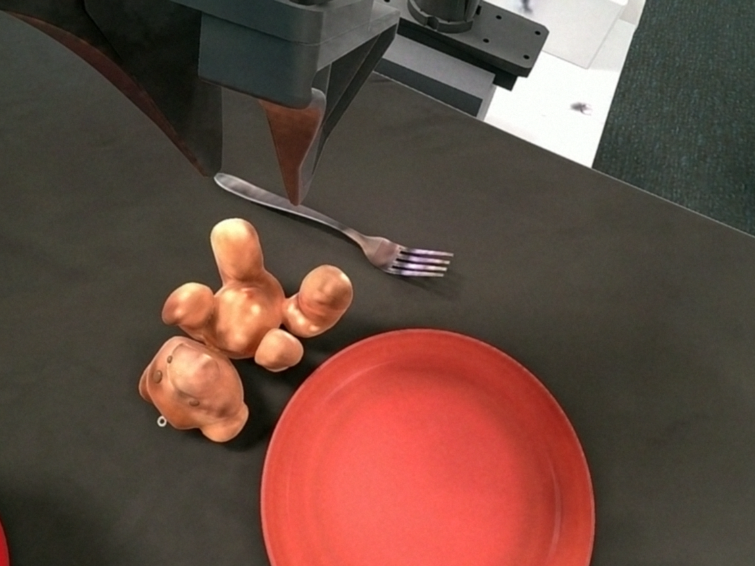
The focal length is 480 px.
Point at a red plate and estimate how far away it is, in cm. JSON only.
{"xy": [424, 477], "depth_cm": 28.2}
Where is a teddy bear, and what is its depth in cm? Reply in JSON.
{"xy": [239, 314], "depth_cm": 26.2}
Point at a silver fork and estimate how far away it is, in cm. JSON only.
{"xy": [382, 257], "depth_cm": 34.4}
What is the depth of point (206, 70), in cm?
8.9
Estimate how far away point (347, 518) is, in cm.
26.7
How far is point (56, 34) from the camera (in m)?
0.12
